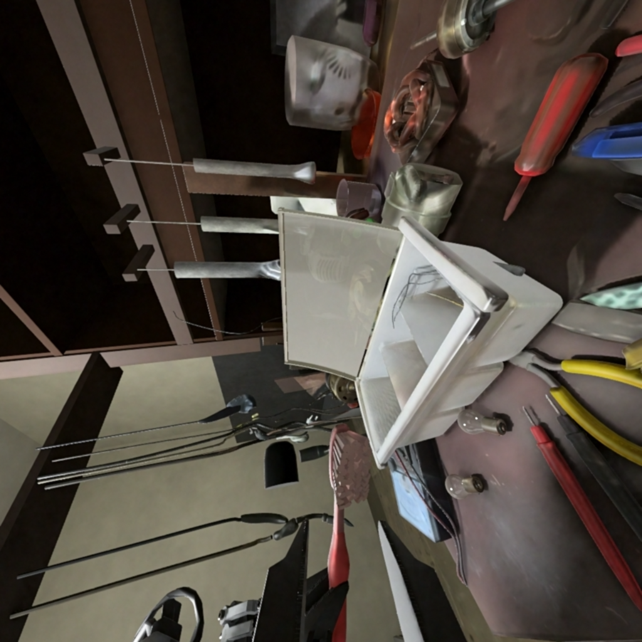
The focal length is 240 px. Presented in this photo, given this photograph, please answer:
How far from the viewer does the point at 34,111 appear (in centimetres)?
54.1

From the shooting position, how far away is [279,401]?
5.858 ft

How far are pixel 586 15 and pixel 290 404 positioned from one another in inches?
75.79

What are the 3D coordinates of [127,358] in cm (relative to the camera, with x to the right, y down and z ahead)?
(-52.6, 10.3, 65.6)

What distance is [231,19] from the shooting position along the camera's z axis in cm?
52.3

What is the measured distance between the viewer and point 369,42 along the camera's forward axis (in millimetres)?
467

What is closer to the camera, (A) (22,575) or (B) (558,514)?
(B) (558,514)

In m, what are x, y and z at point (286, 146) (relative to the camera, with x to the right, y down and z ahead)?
(-0.098, -0.502, 0.693)

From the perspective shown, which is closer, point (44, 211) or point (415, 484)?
point (415, 484)

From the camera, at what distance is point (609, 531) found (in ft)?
0.558

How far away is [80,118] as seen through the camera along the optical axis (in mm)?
564

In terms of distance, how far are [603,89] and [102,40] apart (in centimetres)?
84.5

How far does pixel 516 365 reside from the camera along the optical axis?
216mm

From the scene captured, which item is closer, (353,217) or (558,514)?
(558,514)

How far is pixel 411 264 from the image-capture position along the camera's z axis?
0.256m

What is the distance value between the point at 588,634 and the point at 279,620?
29.0cm

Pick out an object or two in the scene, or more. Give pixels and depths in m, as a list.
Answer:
- red screwdriver [563,110]: 0.157 m
- red brush [353,459]: 0.113 m
- copper wound stator [428,121]: 0.260 m
- black test probe [596,457]: 0.166 m

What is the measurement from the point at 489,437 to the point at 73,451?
0.767 metres
